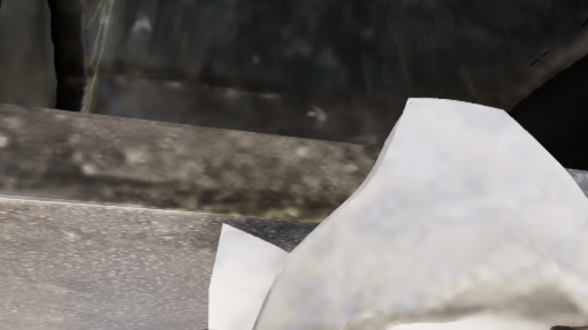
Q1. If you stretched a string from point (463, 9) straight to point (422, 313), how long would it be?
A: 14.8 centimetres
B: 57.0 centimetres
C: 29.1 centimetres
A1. B

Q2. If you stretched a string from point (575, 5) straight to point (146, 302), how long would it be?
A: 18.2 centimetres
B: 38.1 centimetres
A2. B

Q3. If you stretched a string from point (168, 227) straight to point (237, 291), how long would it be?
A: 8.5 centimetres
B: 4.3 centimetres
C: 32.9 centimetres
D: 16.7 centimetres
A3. B

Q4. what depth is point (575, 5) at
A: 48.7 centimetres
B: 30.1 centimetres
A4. A

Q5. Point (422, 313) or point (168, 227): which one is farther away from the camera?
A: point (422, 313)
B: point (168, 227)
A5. B

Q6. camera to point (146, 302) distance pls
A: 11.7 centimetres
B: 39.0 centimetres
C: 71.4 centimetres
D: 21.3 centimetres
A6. B

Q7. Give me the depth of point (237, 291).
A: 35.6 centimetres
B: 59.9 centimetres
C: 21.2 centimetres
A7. C

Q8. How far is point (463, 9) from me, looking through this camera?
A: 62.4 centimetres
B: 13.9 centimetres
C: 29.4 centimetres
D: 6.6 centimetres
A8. A

